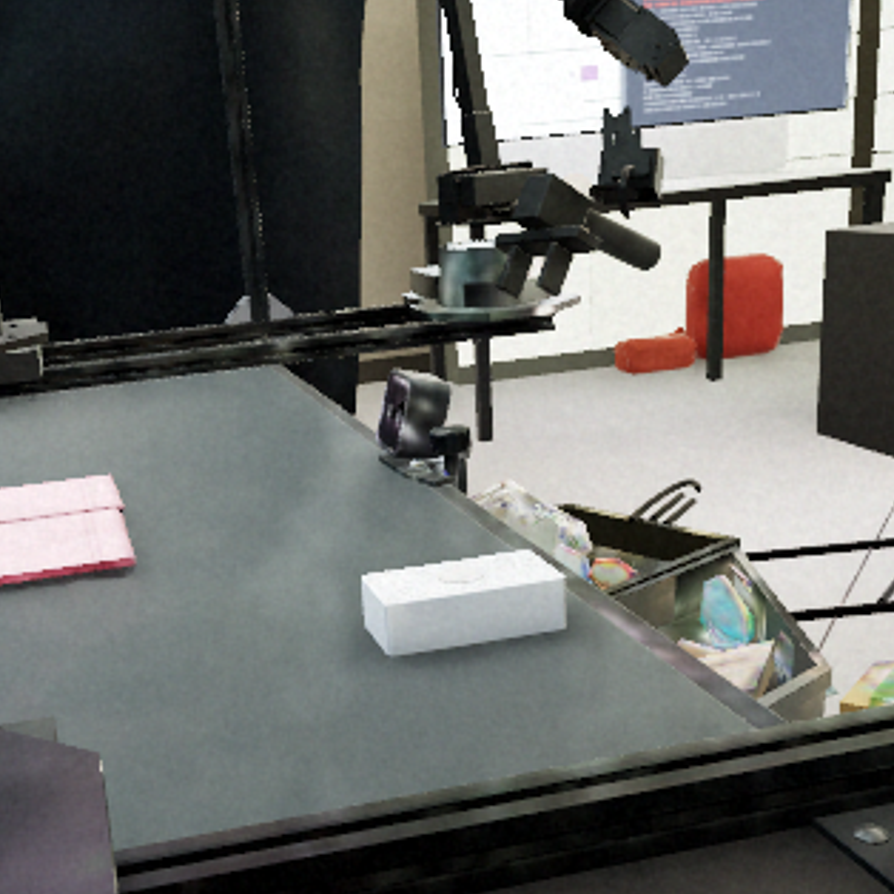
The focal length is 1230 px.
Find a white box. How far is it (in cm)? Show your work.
Location: (442, 590)
Endpoints: (364, 618), (563, 587)
Apparent size = sqrt((563 - 364)^2 + (618 - 587)^2) = 201 px
Physical size ≈ 7.4 cm
Distance = focal length * physical size / apparent size = 1230 * 7.4 / 201 = 45.3 cm
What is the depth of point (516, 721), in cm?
38.6
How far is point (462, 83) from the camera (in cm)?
115.5
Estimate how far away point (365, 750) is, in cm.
37.7
